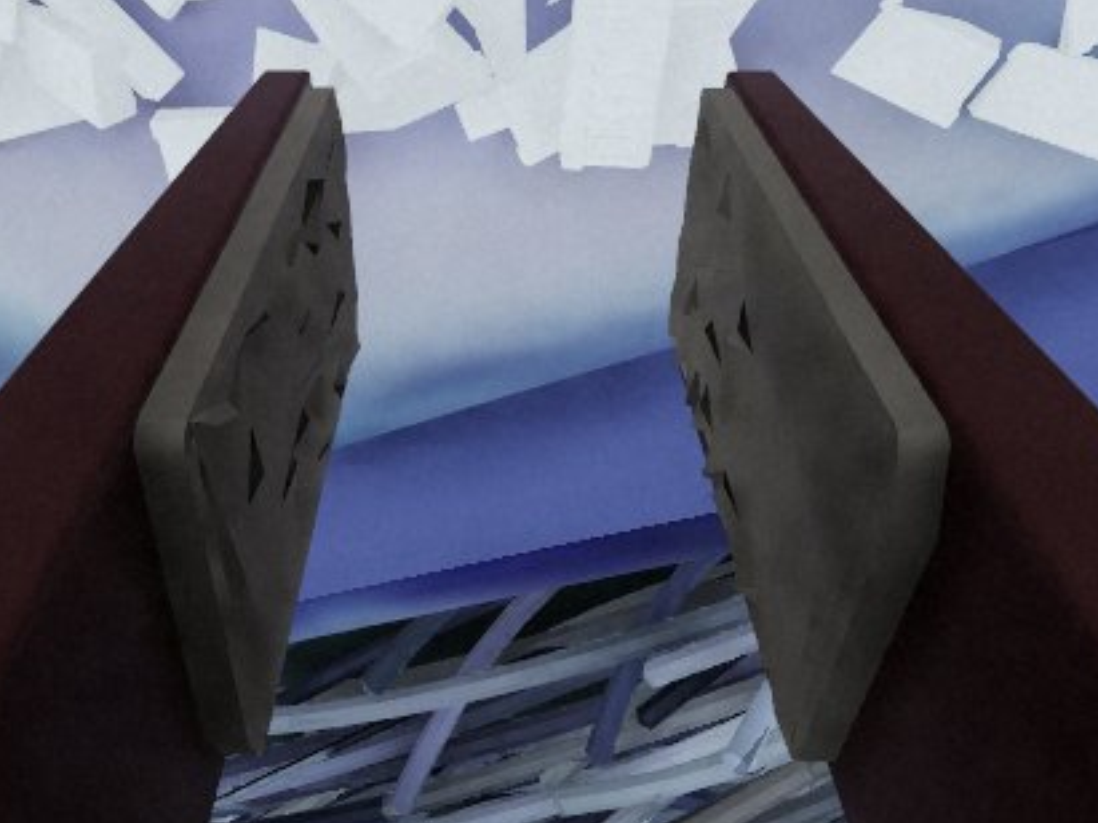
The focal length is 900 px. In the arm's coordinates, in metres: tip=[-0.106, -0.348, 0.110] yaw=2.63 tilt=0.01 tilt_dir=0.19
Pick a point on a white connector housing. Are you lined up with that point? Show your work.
White connector housing: pixel (626, 22)
Going straight down, the gripper lands at: (513, 80)
Gap right in the image ~ 0.011 m
Gap up in the image ~ 0.007 m
Image right, in the arm's axes = (cos(yaw), sin(yaw)) = (cos(2.63), sin(2.63)) = (-0.872, 0.490)
Image up, in the arm's axes = (-sin(yaw), cos(yaw)) = (-0.490, -0.872)
Move = gap right * image right + gap up * image up = 0.011 * (-0.872, 0.490) + 0.007 * (-0.490, -0.872) = (-0.013, -0.001) m
New position = tip + move = (-0.106, -0.348) + (-0.013, -0.001) = (-0.119, -0.349) m
Distance to move = sqrt((-0.013)**2 + (-0.001)**2) = 0.013 m
Lined up (within 0.02 m)? 0.013 < 0.02, so yes
